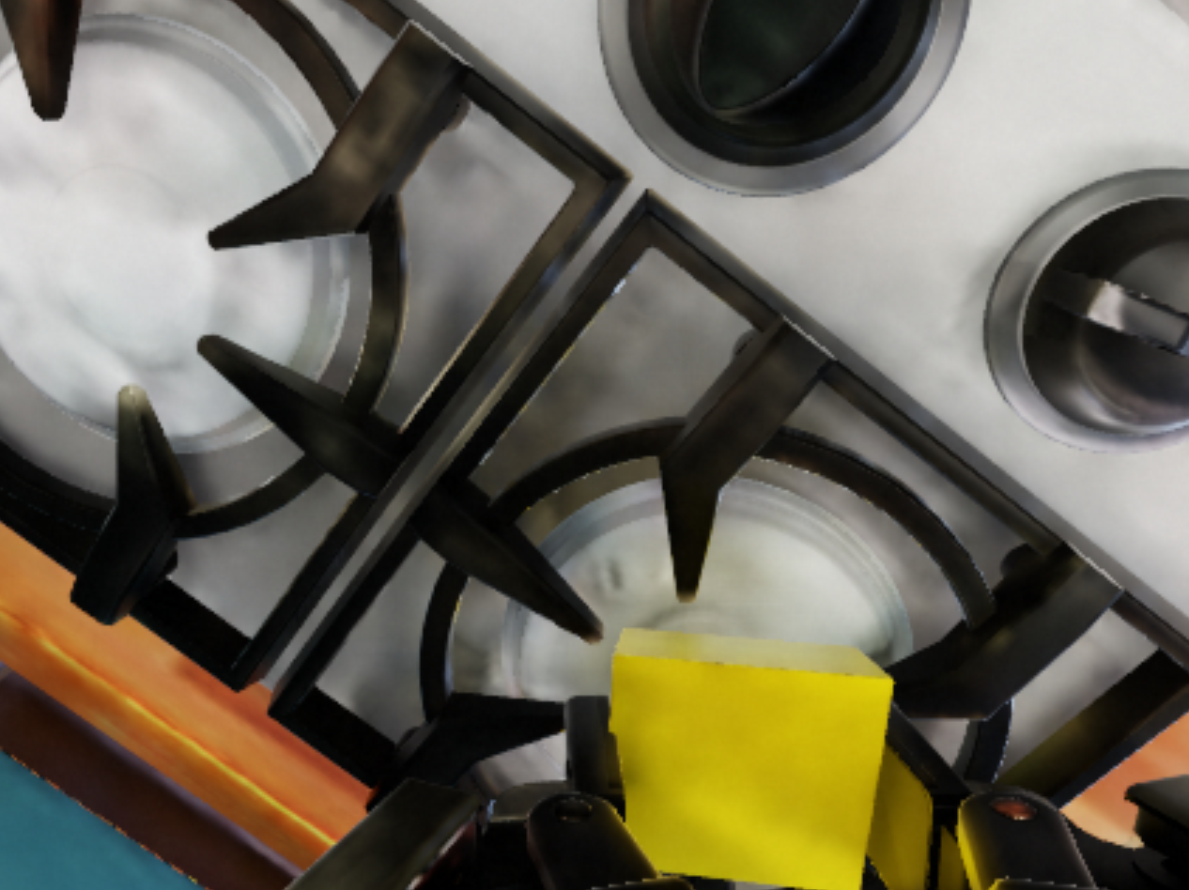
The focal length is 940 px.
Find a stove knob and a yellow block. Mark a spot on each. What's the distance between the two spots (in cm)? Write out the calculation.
Stove knob: pixel (1162, 328), depth: about 14.3 cm
Yellow block: pixel (762, 750), depth: about 14.1 cm
Offset across the image: about 8.9 cm
Depth offset = 14.3 - 14.1 = 0.2 cm
Distance = sqrt(offset across the image^2 + depth offset^2) = sqrt(8.9^2 + 0.2^2) = 8.9 cm
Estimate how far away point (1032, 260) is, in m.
0.160
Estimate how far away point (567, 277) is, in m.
0.178
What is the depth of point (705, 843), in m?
0.149
